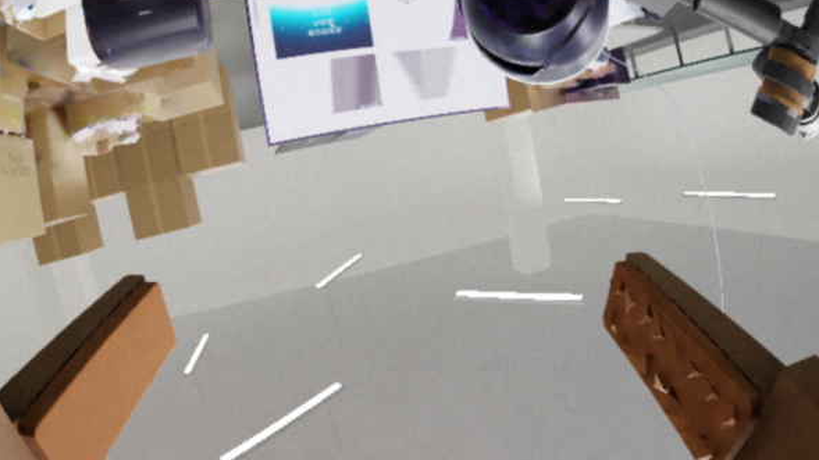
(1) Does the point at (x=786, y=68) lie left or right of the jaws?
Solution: For the point at (x=786, y=68), it's right.
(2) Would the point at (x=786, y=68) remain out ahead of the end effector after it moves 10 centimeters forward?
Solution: yes
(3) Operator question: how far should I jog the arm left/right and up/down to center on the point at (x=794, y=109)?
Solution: Jog 35.7 centimeters to the right and 4.5 centimeters up.
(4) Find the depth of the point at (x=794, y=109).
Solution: Approximately 23.1 centimeters.
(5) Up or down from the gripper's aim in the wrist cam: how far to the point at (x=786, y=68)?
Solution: Roughly 7.8 centimeters up.
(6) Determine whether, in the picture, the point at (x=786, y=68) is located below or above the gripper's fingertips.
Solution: In the picture, the point at (x=786, y=68) is above the gripper's fingertips.
